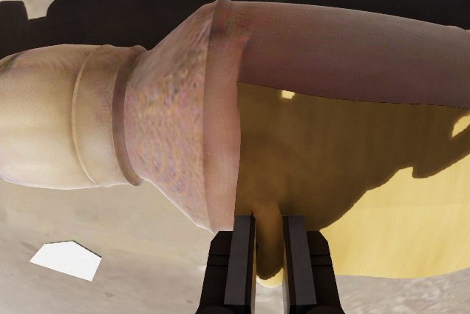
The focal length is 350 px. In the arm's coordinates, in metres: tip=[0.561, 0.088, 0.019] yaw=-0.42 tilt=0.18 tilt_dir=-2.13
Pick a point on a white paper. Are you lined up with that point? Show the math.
White paper: at (69, 255)
Spot straight below the gripper: (270, 192)
Error right in the image ≈ -0.248 m
Error up in the image ≈ -0.241 m
Image right, in the arm's axes = (cos(yaw), sin(yaw)) = (cos(-0.42), sin(-0.42)) = (0.913, -0.408)
Image up, in the arm's axes = (-sin(yaw), cos(yaw)) = (0.408, 0.913)
Move = error right * image right + error up * image up = -0.248 * (0.913, -0.408) + (-0.241) * (0.408, 0.913) = (-0.325, -0.119) m
Goal = tip + move = (0.561, 0.088) + (-0.325, -0.119) = (0.236, -0.031) m
Length of the move = sqrt((-0.325)^2 + (-0.119)^2) = 0.346 m
Lined up (within 0.02 m)? 0.346 >= 0.02, so no
